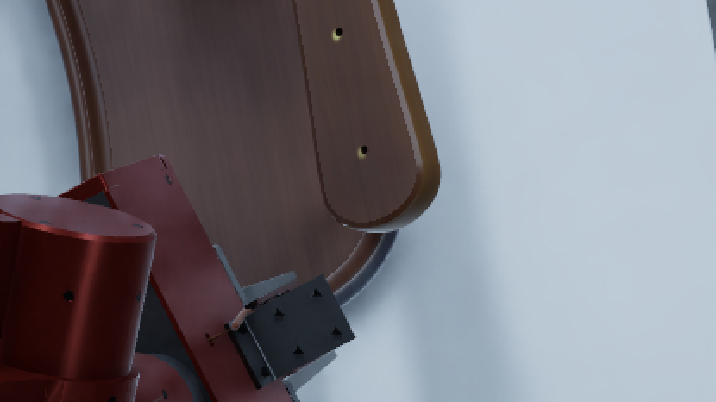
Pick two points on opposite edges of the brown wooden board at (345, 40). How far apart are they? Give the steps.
Real size ≈ 4.0 cm
Opposite edges: (300, 49), (401, 30)
Size in pixels = √((401 − 300)² + (49 − 30)²) = 103 px
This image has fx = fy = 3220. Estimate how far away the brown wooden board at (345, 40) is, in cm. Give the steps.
Depth = focal length × real size / size in pixels = 3220 × 4.0 / 103 = 125.0 cm
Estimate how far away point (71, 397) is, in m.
0.988
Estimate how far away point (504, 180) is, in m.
1.392
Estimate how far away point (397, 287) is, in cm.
137.7
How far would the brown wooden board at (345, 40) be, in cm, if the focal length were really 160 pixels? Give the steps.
Depth = focal length × real size / size in pixels = 160 × 4.0 / 103 = 6.2 cm
